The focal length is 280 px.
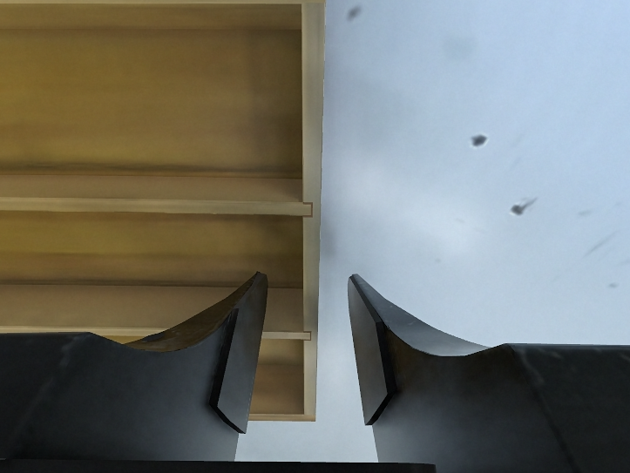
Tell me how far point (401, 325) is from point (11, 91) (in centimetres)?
18.7

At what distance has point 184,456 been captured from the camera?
61 millimetres

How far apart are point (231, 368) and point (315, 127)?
0.08m

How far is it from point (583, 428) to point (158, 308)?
0.17 meters

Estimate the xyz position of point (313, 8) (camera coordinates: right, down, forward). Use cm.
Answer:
(-0.1, -6.7, 8.1)

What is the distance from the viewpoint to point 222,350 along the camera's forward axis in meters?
0.08

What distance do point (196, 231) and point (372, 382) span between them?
114mm

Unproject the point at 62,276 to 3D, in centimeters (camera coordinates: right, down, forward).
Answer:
(-15.1, 2.4, 16.4)

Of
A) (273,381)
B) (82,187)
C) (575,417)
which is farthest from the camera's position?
(273,381)

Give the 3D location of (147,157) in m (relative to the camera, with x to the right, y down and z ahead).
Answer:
(-0.081, -0.039, 0.133)

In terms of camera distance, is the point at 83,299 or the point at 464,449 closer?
the point at 464,449

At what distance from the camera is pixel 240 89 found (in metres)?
0.12

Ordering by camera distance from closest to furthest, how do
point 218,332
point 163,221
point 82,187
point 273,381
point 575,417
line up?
point 575,417
point 218,332
point 82,187
point 163,221
point 273,381

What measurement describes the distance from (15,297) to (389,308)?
205 millimetres

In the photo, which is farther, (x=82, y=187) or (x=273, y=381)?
(x=273, y=381)

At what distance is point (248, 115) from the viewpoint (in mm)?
125

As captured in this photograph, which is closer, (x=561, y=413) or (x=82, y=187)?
(x=561, y=413)

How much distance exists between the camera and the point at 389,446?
8.8 centimetres

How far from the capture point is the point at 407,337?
0.240 ft

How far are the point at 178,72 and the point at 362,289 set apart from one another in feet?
0.40

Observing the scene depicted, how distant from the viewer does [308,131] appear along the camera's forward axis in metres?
0.10

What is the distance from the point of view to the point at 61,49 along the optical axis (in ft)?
0.37

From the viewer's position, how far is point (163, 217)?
0.483 ft
